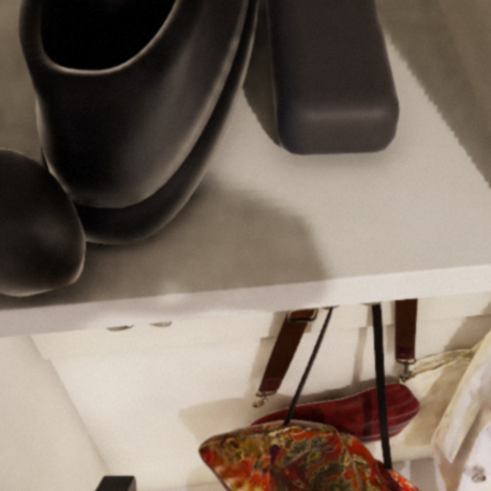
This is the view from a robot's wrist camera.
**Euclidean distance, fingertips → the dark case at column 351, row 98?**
Around 175 millimeters to the dark case.

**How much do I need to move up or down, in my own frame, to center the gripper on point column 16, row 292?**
A correction of 30 millimeters up.

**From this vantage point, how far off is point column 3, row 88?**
339 millimeters from the camera.

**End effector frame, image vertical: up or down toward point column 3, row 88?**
Up, in the image.

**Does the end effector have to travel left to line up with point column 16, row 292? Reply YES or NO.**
YES

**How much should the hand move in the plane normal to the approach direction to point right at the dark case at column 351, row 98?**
You'd move 15 millimeters right and 100 millimeters up.

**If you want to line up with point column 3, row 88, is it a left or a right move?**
Left, judging by the image.

